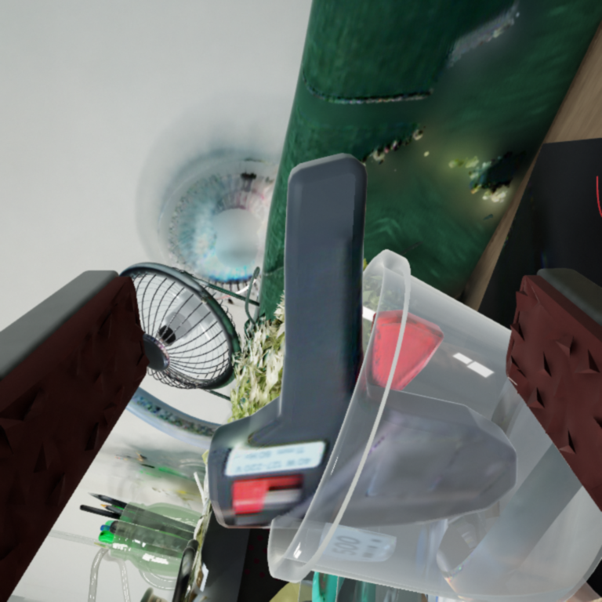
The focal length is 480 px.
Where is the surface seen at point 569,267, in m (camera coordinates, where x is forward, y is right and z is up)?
(0.217, 0.122, 0.015)

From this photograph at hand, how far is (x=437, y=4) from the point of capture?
0.25 metres

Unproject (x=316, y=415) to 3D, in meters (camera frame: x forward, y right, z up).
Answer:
(0.160, 0.005, -0.038)

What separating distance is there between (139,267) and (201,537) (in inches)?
12.43

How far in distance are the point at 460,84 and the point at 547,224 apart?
0.09 metres

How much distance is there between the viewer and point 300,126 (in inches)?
11.74

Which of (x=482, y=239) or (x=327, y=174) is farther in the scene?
(x=482, y=239)

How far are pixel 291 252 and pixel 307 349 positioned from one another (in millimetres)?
32

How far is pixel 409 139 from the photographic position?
0.28m

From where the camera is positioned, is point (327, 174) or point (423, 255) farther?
point (423, 255)

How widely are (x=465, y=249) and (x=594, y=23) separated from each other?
0.14m

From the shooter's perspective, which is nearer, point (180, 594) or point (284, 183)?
point (284, 183)

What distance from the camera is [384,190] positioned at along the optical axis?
303 millimetres

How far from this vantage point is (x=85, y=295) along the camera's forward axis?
0.203 ft

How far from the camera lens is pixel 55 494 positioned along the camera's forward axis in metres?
0.05

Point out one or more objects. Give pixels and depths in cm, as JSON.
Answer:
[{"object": "black desk fan", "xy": [180, 309], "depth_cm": 39.4}, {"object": "curved clear rod", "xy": [93, 570], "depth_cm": 63.1}]

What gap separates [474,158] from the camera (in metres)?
0.29

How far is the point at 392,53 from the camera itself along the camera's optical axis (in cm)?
26.4
